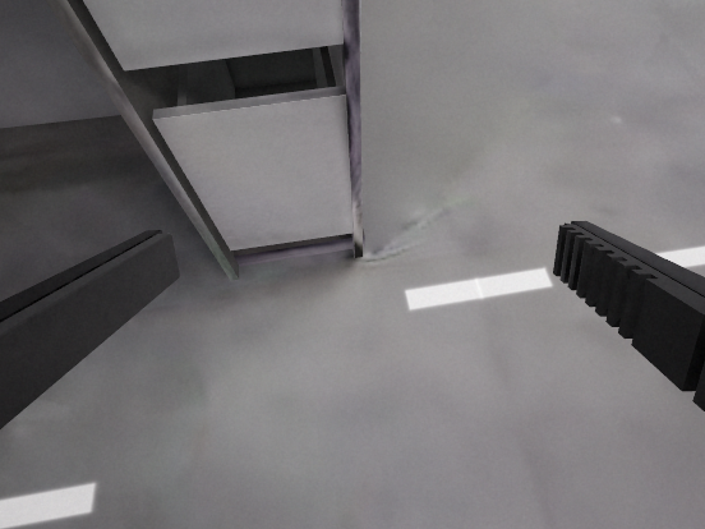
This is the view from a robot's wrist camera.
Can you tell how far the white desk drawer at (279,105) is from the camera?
423 mm

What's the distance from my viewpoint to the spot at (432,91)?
930 mm

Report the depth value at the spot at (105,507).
560 mm

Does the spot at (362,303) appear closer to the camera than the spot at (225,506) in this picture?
no

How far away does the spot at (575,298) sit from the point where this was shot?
676 mm

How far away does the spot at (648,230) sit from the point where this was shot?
733 mm

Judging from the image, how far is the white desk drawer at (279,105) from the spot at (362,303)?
362 mm

